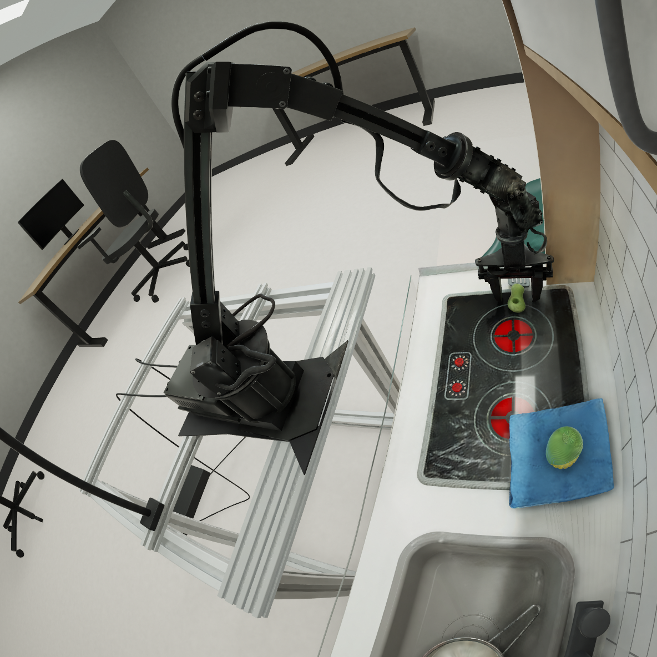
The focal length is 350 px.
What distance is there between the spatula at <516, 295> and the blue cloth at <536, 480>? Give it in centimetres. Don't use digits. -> twenty-four centimetres
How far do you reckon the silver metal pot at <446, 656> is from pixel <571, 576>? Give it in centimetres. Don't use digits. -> sixteen centimetres
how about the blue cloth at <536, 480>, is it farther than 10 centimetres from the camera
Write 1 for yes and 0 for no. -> 1
